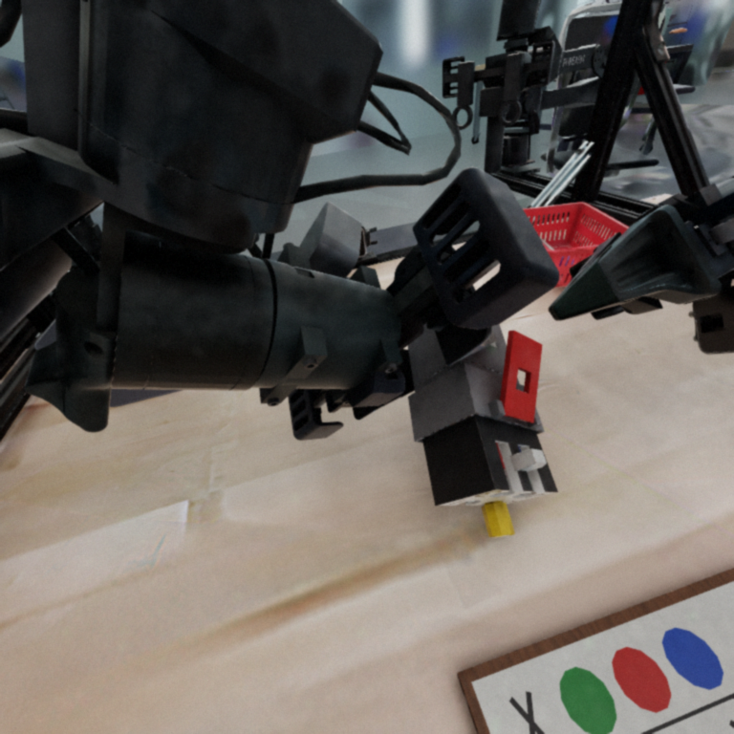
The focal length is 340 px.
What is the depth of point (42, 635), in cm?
20.3
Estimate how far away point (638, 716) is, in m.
0.15
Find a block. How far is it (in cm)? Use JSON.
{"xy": [474, 461], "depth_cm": 17.0}
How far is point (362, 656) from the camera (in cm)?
18.0
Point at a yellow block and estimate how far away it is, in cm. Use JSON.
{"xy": [500, 517], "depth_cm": 18.8}
